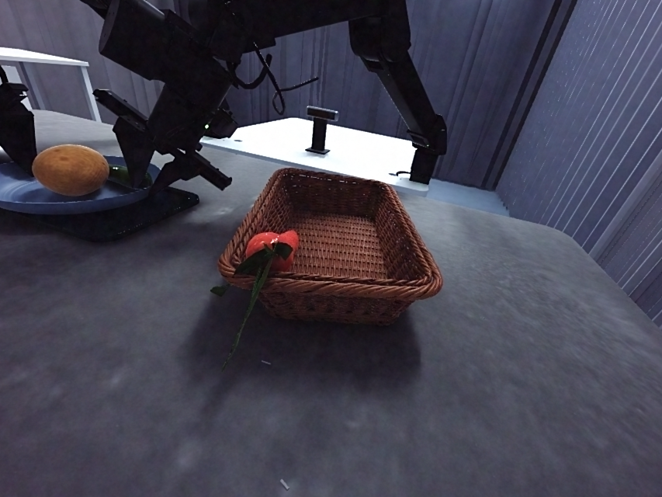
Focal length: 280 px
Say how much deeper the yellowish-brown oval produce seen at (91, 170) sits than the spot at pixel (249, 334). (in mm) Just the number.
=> 142
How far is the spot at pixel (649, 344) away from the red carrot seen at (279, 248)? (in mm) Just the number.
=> 422
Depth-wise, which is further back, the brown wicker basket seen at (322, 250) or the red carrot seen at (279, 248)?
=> brown wicker basket
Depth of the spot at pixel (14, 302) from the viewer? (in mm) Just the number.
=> 261
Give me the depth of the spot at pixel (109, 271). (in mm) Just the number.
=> 306
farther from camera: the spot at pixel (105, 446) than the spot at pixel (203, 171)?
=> nope
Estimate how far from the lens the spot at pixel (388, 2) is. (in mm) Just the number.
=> 391
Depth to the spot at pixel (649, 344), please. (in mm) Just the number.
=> 290
